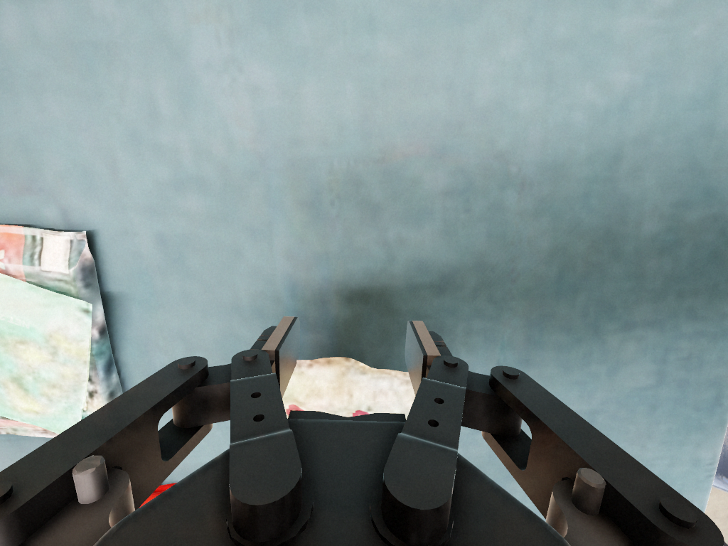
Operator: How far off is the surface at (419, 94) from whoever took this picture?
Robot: 16.6 centimeters
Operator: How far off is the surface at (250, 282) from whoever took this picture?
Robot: 19.4 centimeters
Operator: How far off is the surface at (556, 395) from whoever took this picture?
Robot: 21.4 centimeters
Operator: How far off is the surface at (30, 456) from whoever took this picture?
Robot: 6.5 centimeters
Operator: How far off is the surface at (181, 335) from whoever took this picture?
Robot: 20.5 centimeters
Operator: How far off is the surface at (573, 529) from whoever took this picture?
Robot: 6.3 centimeters
